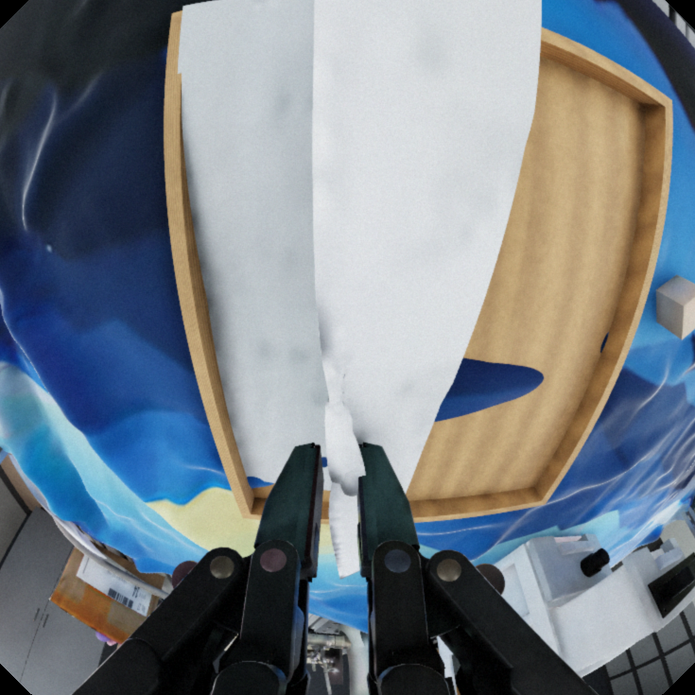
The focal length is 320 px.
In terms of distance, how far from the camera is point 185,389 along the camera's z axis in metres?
0.193

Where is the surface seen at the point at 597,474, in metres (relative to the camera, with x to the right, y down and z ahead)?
(0.254, 0.129, 0.243)

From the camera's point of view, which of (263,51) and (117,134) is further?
(117,134)

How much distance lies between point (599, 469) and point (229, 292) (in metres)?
0.359

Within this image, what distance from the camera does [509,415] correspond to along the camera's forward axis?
0.641 ft

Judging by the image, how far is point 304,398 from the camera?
181 millimetres

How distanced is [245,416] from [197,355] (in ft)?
0.178

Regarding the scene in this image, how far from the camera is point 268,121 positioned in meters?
0.103

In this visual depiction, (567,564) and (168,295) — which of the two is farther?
(567,564)

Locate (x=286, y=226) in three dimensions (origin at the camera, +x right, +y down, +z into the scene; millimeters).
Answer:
(-27, -52, 131)

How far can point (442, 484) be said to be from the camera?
229mm

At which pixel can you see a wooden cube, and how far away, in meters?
[682,313], 0.135 meters

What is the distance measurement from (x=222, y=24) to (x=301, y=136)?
0.213 feet

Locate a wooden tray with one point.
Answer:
[609, 367]

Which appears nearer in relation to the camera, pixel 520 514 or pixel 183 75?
pixel 183 75

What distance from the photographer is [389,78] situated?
42 mm

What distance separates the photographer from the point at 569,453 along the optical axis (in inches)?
7.82

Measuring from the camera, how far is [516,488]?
0.239 metres

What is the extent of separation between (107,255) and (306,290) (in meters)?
0.124
